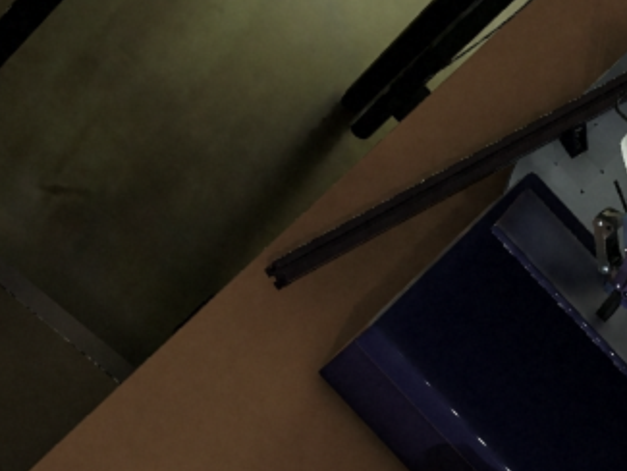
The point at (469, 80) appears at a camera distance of 487 centimeters.
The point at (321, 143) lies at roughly 595 centimeters from the camera.
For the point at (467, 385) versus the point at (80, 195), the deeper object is the point at (80, 195).
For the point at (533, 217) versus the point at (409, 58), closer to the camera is the point at (533, 217).
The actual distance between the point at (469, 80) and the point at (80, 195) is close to 97 centimeters.
